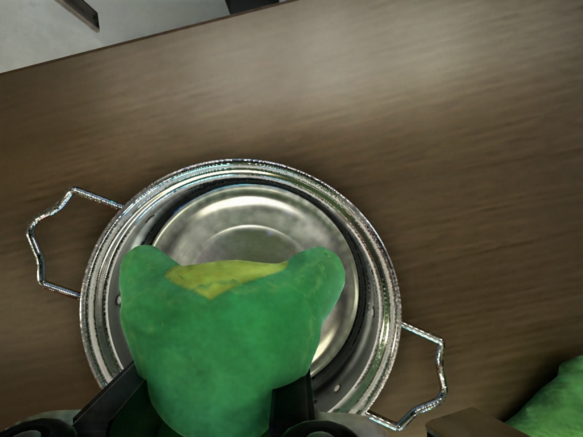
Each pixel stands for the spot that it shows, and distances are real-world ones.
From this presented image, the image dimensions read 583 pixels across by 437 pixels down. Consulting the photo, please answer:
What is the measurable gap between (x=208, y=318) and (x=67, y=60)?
0.12 metres

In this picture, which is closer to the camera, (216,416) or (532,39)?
(216,416)

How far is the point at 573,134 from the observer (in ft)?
0.46

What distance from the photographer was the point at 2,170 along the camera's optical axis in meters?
0.14

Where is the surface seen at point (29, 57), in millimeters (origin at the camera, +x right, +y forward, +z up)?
(-575, 816, 354)

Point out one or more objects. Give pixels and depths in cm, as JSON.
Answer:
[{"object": "green doll", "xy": [210, 381], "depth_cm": 6.6}]

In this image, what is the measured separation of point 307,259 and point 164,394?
0.126 feet

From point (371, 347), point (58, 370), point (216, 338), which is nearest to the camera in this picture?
point (216, 338)

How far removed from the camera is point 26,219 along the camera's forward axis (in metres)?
0.14

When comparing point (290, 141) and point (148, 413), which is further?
point (290, 141)

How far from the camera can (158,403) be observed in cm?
7.0

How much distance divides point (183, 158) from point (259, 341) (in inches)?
3.66

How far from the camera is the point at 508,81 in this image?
138mm

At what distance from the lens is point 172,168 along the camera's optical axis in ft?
0.46

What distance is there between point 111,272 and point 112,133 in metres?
0.05

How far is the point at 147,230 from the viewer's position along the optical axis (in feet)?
0.44

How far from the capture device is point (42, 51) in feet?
2.67

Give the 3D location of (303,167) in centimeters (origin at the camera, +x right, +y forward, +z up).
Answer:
(0.5, 14.1, 1.9)
